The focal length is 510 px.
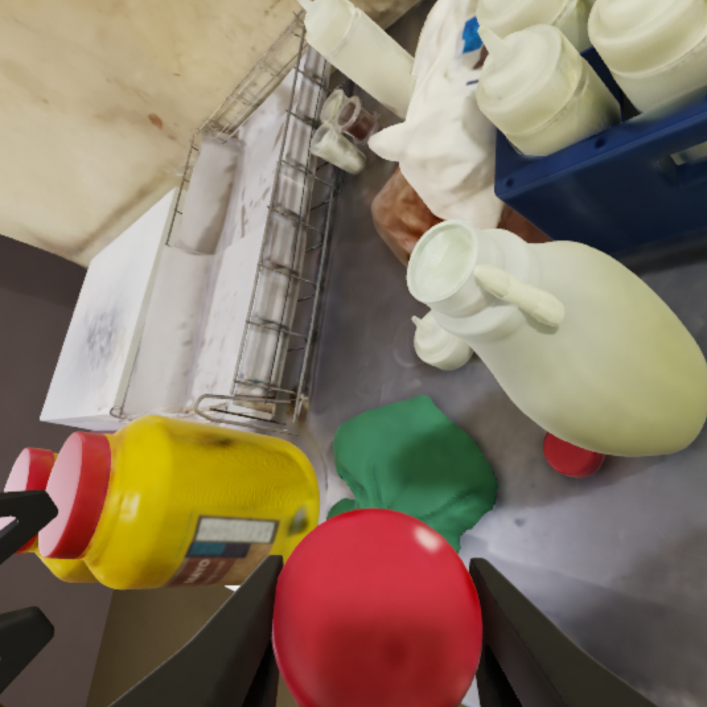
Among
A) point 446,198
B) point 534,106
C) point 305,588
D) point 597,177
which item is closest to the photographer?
point 305,588

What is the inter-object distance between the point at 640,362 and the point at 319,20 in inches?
17.94

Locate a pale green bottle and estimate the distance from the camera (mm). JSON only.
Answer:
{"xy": [586, 361], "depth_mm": 217}

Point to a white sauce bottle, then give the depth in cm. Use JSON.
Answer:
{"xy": [566, 98], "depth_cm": 28.2}

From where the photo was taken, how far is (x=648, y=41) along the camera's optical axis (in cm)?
23.6

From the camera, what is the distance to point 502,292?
181mm

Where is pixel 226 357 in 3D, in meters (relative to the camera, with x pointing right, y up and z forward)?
(-0.195, -0.006, 0.785)

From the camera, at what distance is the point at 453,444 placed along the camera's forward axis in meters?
0.430

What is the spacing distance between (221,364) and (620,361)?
0.649 meters

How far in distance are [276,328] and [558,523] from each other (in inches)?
13.94

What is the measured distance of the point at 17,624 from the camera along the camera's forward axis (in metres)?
0.170

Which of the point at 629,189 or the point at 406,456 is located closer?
the point at 629,189

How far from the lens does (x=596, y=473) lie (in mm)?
353

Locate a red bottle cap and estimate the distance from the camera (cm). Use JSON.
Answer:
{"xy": [349, 617], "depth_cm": 9.2}

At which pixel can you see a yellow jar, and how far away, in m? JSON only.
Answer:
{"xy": [164, 525], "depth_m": 0.418}

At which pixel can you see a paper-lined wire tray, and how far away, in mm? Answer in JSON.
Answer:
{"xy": [189, 344], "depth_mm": 876}

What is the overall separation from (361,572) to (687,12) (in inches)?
10.78

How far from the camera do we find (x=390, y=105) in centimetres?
58.5

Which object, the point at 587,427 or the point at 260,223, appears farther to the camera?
the point at 260,223

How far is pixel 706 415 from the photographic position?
12.13 inches

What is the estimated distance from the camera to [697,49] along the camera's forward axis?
242mm

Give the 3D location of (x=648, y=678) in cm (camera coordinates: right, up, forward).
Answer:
(16.7, -18.4, 30.4)
